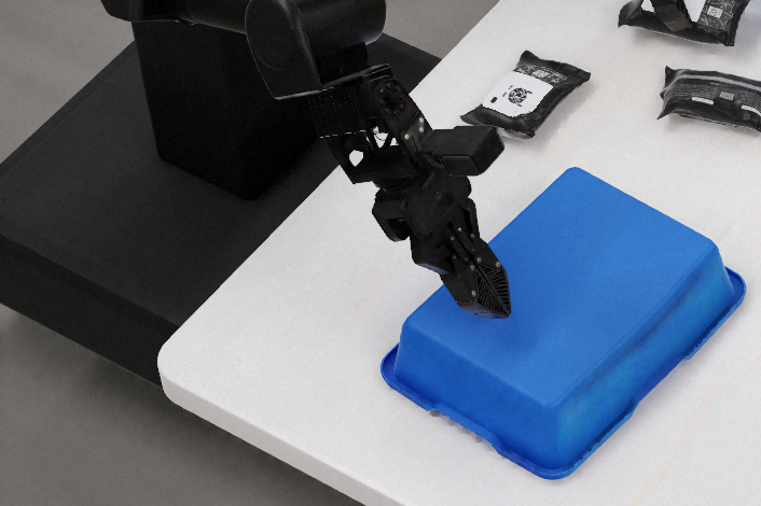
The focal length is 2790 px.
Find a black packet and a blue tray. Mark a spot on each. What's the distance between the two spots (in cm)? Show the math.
Black packet: pixel (516, 97), depth ≈ 298.7 cm
Blue tray: pixel (538, 369), depth ≈ 267.1 cm
Difference in the image plane ≈ 28.6 cm
Depth difference = 298.7 - 267.1 = 31.6 cm
Total distance = √(difference in the image plane² + depth difference²) = √(28.6² + 31.6²) = 42.6 cm
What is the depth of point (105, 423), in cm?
373.4
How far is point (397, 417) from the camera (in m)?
2.744
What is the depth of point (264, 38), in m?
2.501
